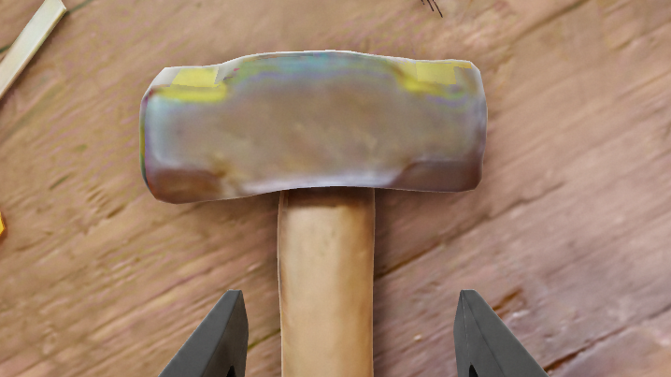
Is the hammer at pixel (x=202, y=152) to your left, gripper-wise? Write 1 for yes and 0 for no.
1
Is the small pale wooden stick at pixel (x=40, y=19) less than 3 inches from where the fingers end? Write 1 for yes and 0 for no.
0
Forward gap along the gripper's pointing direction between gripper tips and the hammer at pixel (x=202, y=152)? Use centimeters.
Roughly 4.7 centimeters.
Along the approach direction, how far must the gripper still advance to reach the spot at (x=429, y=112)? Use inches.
Approx. 2.1 inches.
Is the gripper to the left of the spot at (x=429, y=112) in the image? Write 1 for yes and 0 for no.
1
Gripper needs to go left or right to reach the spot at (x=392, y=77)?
Pretty sure it's right.
